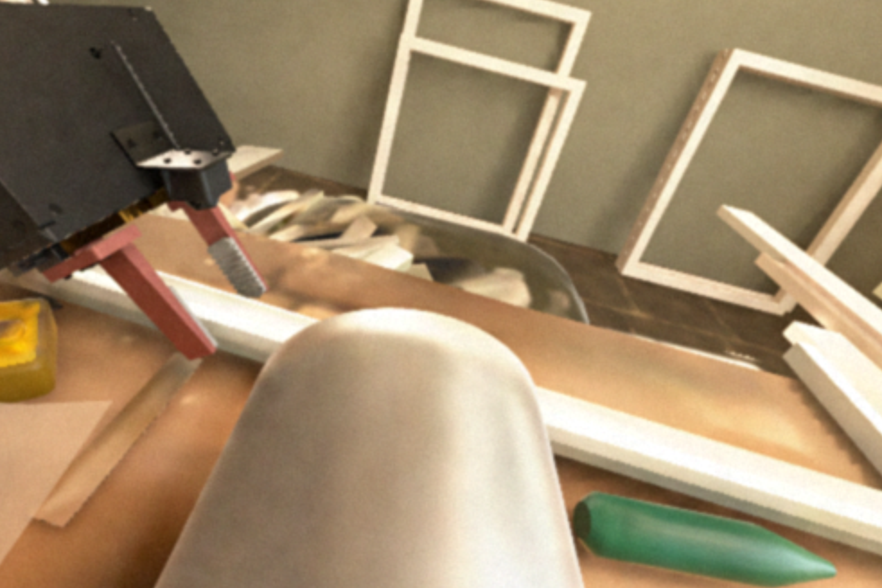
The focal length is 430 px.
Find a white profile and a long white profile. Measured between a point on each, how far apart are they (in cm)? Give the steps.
White profile: pixel (735, 218), depth: about 74.2 cm
Long white profile: pixel (586, 425), depth: about 24.2 cm
Offset in the image plane: about 51.0 cm
Depth offset = 74.2 - 24.2 = 50.0 cm
Straight-line distance = sqrt(offset in the image plane^2 + depth offset^2) = sqrt(51.0^2 + 50.0^2) = 71.4 cm
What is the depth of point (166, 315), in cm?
22.2
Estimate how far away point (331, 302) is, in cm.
34.4
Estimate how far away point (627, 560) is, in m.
0.208
